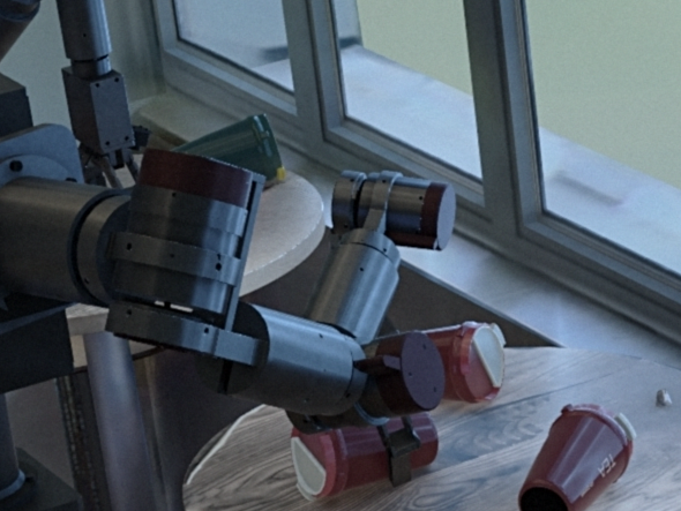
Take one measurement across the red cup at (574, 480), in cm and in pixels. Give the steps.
Physical size ≈ 7.7 cm
Endpoints: (540, 448), (596, 500)
Apparent size = sqrt((596 - 540)^2 + (500 - 448)^2) = 76 px
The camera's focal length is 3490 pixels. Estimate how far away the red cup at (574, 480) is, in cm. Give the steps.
Depth = focal length * physical size / apparent size = 3490 * 7.7 / 76 = 353.6 cm
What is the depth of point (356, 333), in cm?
321.6
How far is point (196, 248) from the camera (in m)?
2.871
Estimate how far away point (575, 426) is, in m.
3.495
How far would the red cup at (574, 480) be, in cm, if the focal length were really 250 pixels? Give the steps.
Depth = focal length * physical size / apparent size = 250 * 7.7 / 76 = 25.3 cm
